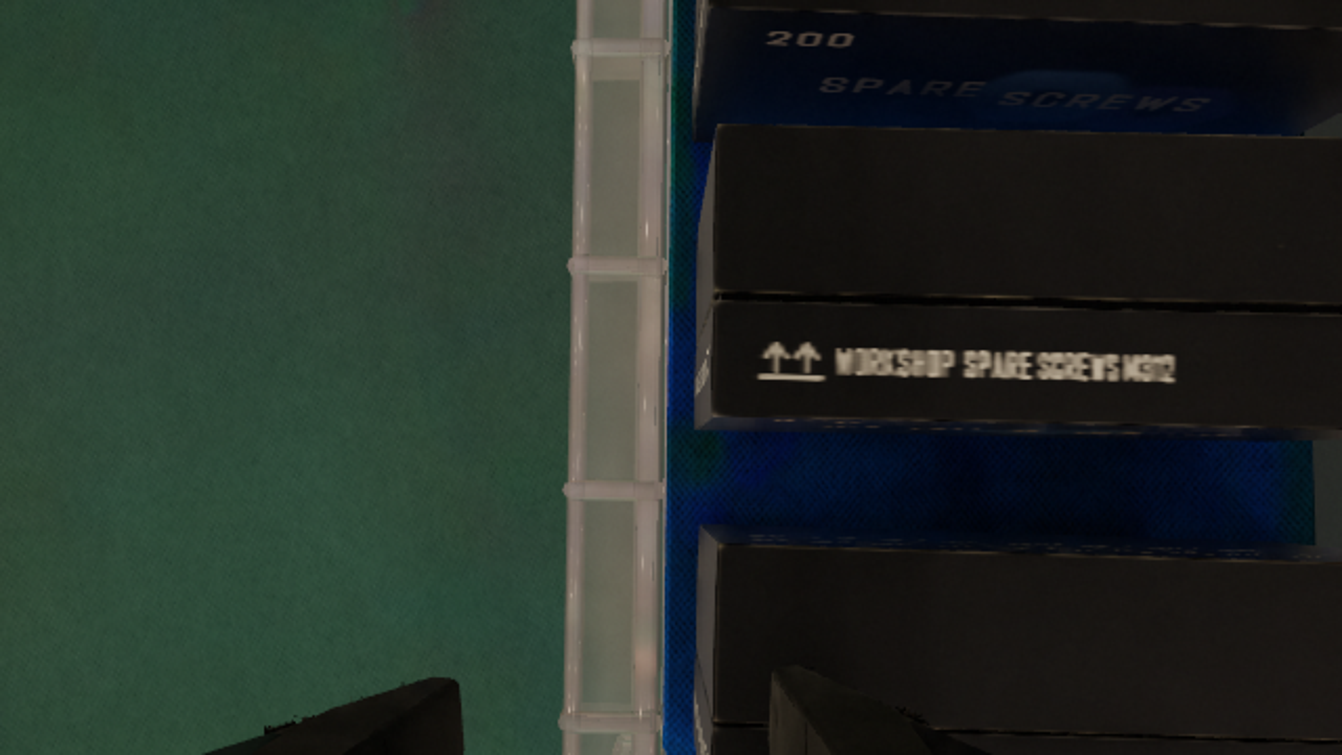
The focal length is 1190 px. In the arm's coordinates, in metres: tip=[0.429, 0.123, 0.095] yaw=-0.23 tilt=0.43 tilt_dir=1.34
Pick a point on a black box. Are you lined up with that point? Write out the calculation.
Black box: at (881, 200)
Spot straight below the gripper: (590, 696)
Offset right in the picture ≈ 0.048 m
Offset up in the picture ≈ 0.076 m
Picture right, in the arm's axes = (cos(yaw), sin(yaw)) = (cos(-0.23), sin(-0.23)) = (0.974, -0.228)
Picture up, in the arm's axes = (-sin(yaw), cos(yaw)) = (0.228, 0.974)
Move = offset right · picture right + offset up · picture up = 0.048 · (0.974, -0.228) + 0.076 · (0.228, 0.974) = (0.064, 0.063) m
New position = tip + move = (0.429, 0.123) + (0.064, 0.063) = (0.493, 0.186) m
Distance to move = √(0.064² + 0.063²) = 0.090 m
Lined up (within 0.02 m)? 0.090 ≥ 0.02, so no
